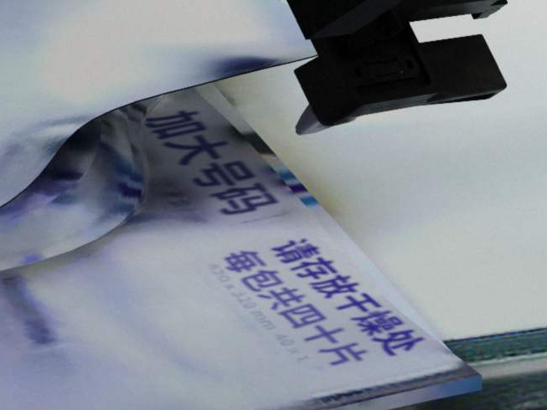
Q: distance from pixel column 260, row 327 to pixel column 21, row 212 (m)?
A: 0.10
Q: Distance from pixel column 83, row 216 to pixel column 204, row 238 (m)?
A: 0.05
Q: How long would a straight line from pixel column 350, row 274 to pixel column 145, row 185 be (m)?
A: 0.10
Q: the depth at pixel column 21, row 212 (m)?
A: 1.23
